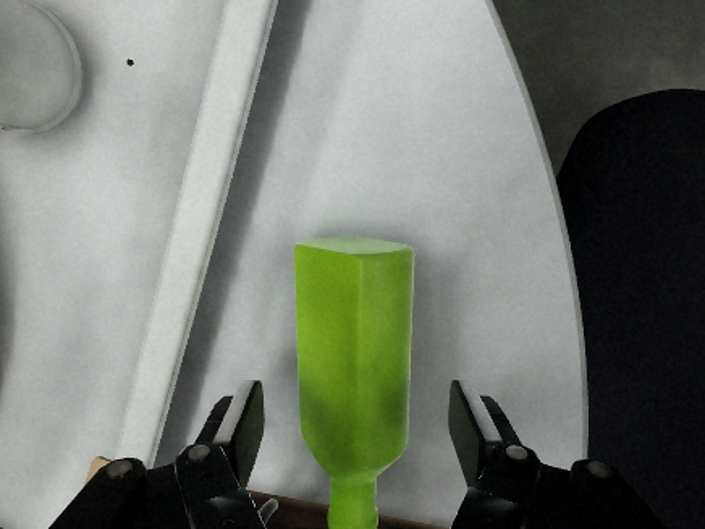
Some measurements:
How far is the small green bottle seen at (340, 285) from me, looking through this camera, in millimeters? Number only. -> 155
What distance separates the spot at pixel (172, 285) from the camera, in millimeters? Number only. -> 162
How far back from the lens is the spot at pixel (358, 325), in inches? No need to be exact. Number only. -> 6
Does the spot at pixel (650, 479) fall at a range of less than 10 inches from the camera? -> No
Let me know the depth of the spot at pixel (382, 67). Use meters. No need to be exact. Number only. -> 0.18
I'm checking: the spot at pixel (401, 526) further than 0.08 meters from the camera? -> Yes
